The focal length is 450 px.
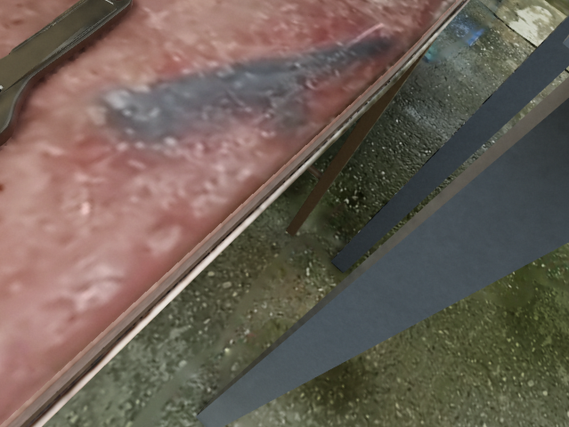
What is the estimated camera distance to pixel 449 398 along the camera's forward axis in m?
1.035

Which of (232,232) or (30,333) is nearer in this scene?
(30,333)

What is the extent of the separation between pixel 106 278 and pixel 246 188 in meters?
0.091

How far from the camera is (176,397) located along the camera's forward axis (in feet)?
2.855

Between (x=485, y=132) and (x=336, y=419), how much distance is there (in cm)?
64.2

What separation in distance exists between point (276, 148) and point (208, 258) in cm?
8.1

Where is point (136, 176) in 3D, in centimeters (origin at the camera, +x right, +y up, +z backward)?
(-7.9, 2.0, -24.7)

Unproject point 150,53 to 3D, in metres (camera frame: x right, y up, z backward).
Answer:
(-0.085, 0.102, -0.293)

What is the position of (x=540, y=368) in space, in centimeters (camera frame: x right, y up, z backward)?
(66.2, -40.0, -115.1)

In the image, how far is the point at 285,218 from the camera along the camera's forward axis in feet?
3.744

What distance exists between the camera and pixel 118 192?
23.9 centimetres

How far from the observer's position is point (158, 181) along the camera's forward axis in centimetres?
24.9

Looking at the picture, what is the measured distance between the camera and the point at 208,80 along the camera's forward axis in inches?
11.68

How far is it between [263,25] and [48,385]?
0.273 meters

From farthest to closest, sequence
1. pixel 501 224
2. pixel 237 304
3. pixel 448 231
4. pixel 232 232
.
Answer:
pixel 237 304 → pixel 232 232 → pixel 448 231 → pixel 501 224

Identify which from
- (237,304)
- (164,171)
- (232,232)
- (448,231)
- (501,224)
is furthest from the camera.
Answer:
(237,304)

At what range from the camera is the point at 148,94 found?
27.6 centimetres

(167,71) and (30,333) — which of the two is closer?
(30,333)

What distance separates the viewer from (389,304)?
0.268m

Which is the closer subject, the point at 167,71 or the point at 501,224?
the point at 501,224

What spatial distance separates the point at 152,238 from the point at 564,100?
18.7cm

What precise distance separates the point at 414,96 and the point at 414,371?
3.020 ft

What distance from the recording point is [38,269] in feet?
0.685
